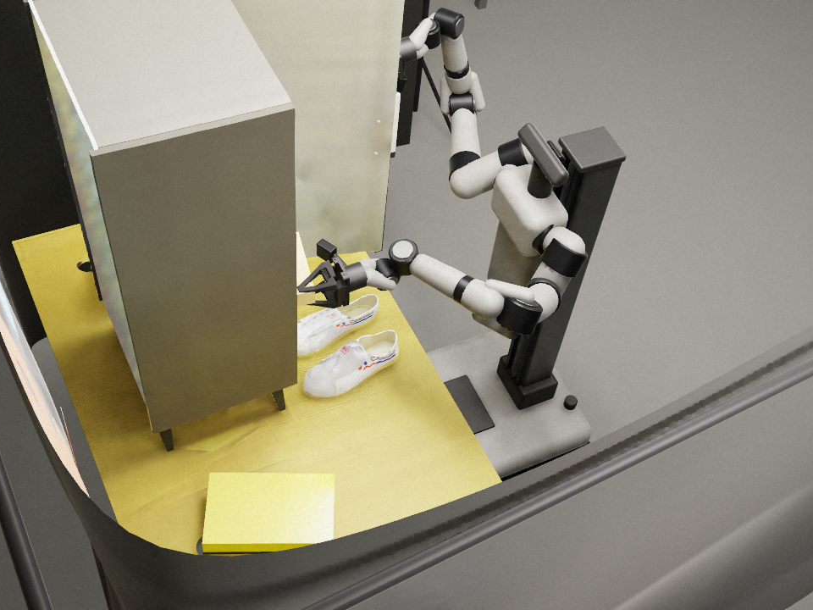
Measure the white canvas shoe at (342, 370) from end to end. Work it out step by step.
True span ≈ 26.2 cm
Endpoints: (307, 395), (397, 334)
Apparent span = √((397 − 307)² + (395 − 334)²) = 109 px
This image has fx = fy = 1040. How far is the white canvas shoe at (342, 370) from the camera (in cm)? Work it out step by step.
Distance = focal length × true span / apparent span = 1040 × 26.2 / 109 = 250.0 cm
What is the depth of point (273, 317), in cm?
209.9
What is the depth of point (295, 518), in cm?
217.9
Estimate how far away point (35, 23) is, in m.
1.739
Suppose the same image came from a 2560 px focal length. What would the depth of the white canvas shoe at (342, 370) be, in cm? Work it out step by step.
Distance = focal length × true span / apparent span = 2560 × 26.2 / 109 = 615.3 cm
